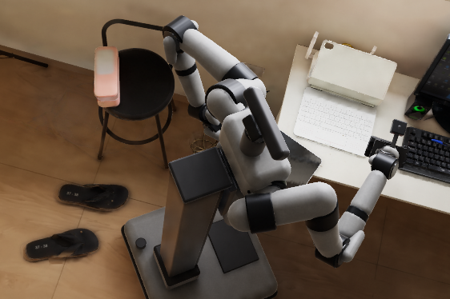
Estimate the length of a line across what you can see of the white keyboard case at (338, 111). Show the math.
True span ≈ 32.6 cm
Edges: (327, 146), (359, 50)
Span in pixels = √((359 - 327)² + (146 - 50)²) = 101 px
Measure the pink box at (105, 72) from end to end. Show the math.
True span ≈ 22.3 cm
Edges: (105, 46), (107, 107)
Span in pixels = √((107 - 105)² + (107 - 46)²) = 61 px
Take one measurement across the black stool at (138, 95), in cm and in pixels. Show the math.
True span ≈ 39.1 cm
Edges: (132, 144), (145, 48)
Span in pixels = √((145 - 132)² + (144 - 48)²) = 97 px
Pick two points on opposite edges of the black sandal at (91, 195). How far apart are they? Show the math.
True span ≈ 27.7 cm
Edges: (58, 194), (127, 198)
Span in pixels = √((127 - 58)² + (198 - 194)²) = 69 px
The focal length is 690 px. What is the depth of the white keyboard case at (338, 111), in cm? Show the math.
Depth = focal length · true span / span in pixels = 690 · 32.6 / 101 = 222.7 cm
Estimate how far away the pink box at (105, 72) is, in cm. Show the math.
Depth = focal length · true span / span in pixels = 690 · 22.3 / 61 = 252.2 cm
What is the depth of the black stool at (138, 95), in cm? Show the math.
Depth = focal length · true span / span in pixels = 690 · 39.1 / 97 = 278.1 cm
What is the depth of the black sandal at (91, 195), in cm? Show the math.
Depth = focal length · true span / span in pixels = 690 · 27.7 / 69 = 277.0 cm
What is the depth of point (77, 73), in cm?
306.0
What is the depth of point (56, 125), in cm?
295.4
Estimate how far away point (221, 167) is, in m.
1.697
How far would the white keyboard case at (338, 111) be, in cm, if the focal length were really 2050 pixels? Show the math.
Depth = focal length · true span / span in pixels = 2050 · 32.6 / 101 = 661.7 cm
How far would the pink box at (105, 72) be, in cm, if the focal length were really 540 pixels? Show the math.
Depth = focal length · true span / span in pixels = 540 · 22.3 / 61 = 197.4 cm
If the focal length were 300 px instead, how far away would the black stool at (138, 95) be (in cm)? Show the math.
Depth = focal length · true span / span in pixels = 300 · 39.1 / 97 = 120.9 cm
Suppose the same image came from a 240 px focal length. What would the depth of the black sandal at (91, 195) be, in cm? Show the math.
Depth = focal length · true span / span in pixels = 240 · 27.7 / 69 = 96.3 cm
